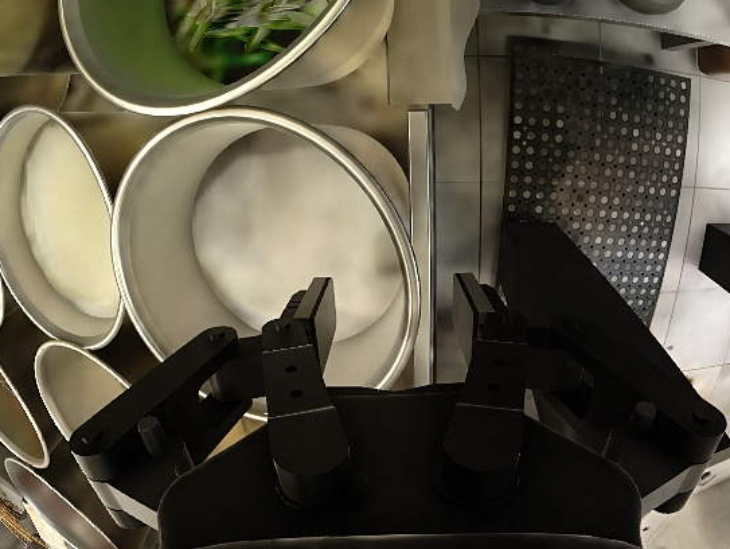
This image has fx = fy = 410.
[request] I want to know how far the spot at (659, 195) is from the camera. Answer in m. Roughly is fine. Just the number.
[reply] 0.84
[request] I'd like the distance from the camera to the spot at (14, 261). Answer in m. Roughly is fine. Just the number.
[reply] 0.18
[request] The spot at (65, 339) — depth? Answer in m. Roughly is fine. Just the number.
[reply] 0.18
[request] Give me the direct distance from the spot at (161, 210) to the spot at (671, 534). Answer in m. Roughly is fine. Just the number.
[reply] 0.35
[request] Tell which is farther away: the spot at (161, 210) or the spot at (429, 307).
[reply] spot at (429, 307)
